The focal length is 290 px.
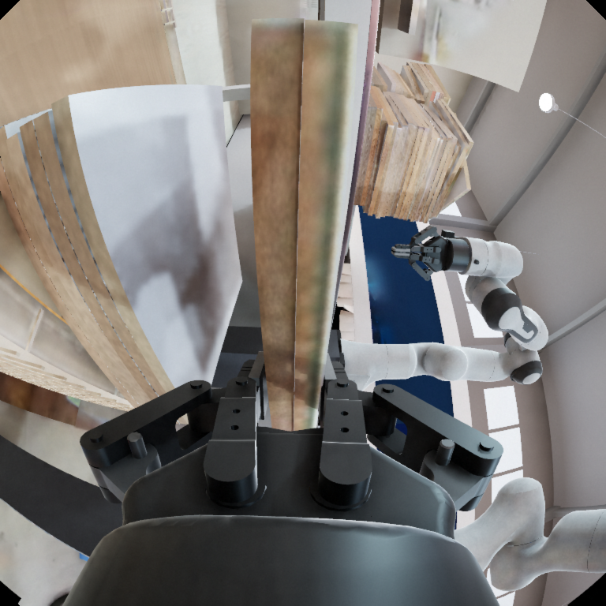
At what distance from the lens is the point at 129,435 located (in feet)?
0.228

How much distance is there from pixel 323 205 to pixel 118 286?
0.411 ft

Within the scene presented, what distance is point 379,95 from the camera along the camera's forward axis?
552mm

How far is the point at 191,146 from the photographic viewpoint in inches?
8.00

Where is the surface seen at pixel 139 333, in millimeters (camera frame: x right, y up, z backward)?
(-104, -19, -160)

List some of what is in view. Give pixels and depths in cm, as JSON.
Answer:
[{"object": "stacked panel", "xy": [84, 257], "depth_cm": 12.1}]

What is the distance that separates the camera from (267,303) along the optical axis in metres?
0.095

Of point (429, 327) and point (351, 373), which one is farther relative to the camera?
point (429, 327)

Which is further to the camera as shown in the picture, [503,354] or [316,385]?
[503,354]

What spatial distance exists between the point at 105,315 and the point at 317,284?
143mm

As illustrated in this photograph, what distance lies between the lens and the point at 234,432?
2.83 inches

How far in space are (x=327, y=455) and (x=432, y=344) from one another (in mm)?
906

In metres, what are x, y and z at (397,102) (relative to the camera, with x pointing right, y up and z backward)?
(0.233, 0.494, -0.559)

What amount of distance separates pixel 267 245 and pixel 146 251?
117mm

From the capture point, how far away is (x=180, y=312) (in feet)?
0.700

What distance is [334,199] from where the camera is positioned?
7.2cm

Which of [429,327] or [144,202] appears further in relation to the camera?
[429,327]

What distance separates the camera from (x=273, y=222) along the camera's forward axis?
0.077 meters
